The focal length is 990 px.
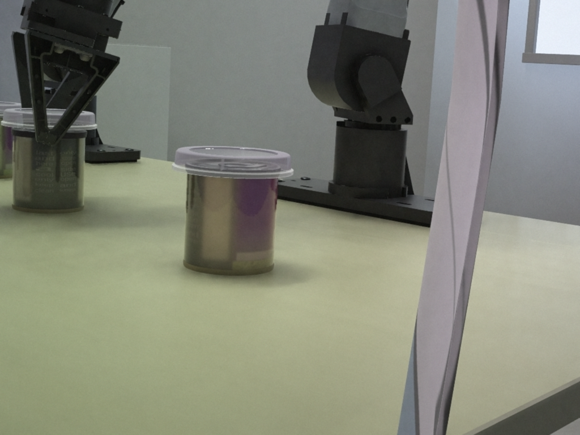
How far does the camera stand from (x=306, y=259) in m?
0.637

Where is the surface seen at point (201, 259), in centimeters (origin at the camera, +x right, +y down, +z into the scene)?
(-5.2, 2.5, 58.0)

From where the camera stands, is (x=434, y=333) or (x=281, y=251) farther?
(x=281, y=251)

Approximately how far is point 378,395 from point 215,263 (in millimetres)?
213

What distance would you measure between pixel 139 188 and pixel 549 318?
49.6 cm

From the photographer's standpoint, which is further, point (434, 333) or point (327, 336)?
point (327, 336)

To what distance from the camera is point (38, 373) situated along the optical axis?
0.387 meters

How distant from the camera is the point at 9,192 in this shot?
85.7 cm

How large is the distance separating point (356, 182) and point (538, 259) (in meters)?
0.205

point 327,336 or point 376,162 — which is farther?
point 376,162

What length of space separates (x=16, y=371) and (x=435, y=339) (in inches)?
8.23

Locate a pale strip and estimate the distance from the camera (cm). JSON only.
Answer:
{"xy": [439, 331], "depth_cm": 23.3}

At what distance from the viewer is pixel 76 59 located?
719 mm

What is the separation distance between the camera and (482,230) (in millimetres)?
789

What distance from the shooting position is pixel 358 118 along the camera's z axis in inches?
33.03

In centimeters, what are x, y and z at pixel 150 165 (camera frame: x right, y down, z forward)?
(-15.8, -5.9, 112.1)

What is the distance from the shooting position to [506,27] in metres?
0.192

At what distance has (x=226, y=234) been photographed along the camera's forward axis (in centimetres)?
57.4
